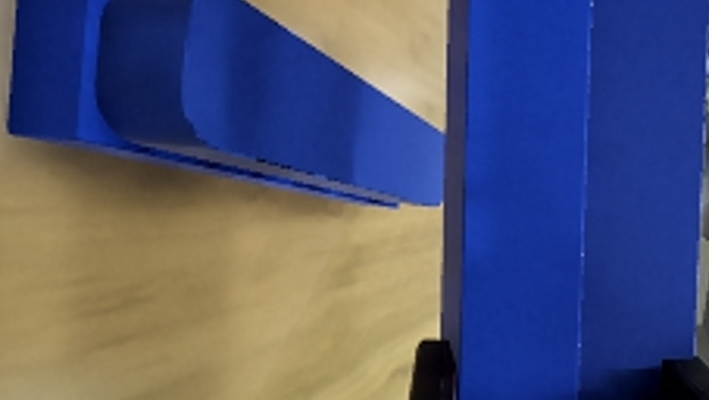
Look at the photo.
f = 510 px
- viewer distance to the surface at 470,123: 3 in
- deeper object, the surface at 345,232 vs the surface at 669,339: The surface at 345,232
- the surface at 379,289 compared to the surface at 151,204, nearer: The surface at 151,204
- nearer to lens (the surface at 420,310 / the surface at 498,267): The surface at 498,267
